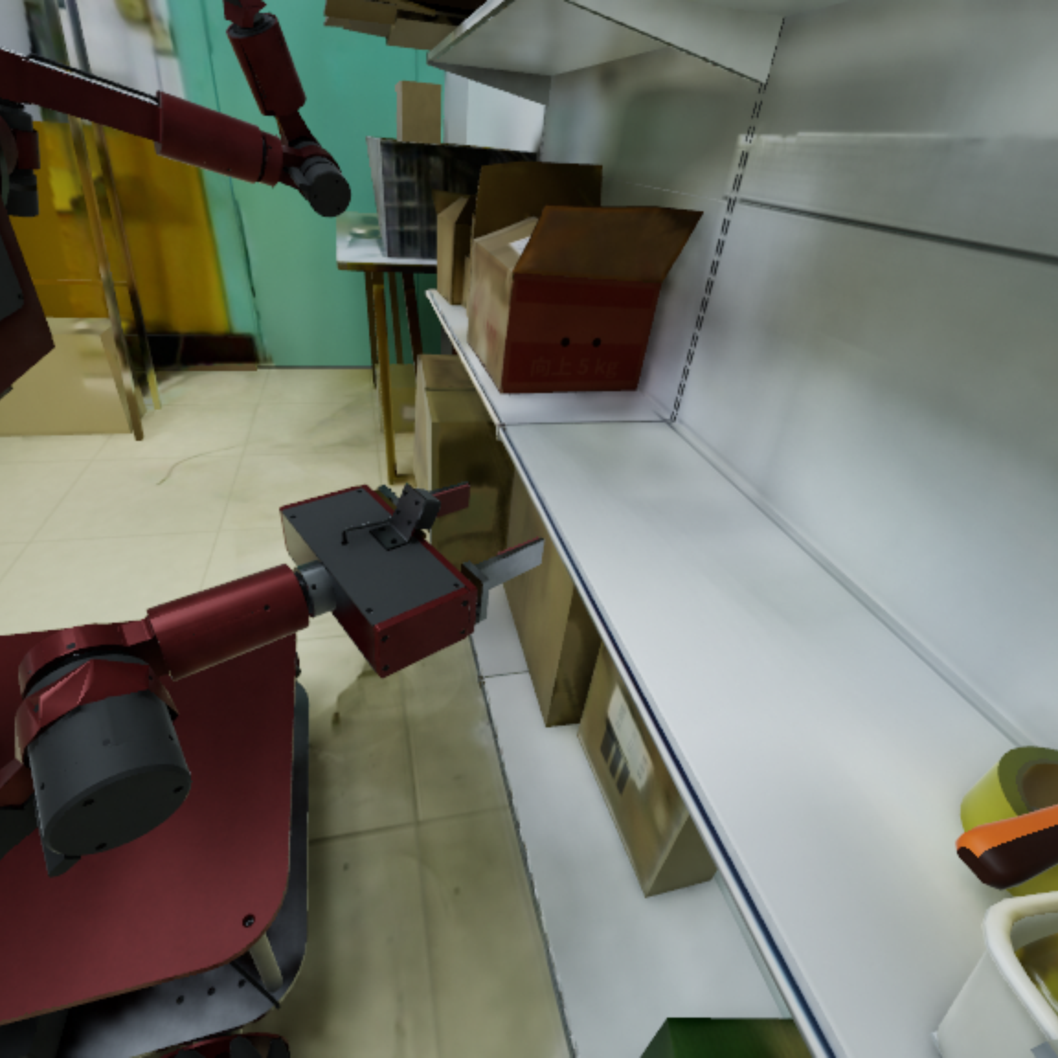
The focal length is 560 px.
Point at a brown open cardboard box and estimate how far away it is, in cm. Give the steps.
Pixel: (449, 254)
Edge pixels: (441, 295), (454, 193)
Size in the image = sqrt((454 - 441)^2 + (295 - 193)^2) = 103 px
True size ≈ 25.6 cm
Distance = focal length * true size / size in the image = 560 * 25.6 / 103 = 139.2 cm
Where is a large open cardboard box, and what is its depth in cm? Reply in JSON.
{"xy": [537, 326], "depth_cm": 89.8}
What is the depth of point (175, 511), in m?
1.790
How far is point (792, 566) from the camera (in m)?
0.603
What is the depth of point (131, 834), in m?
0.279
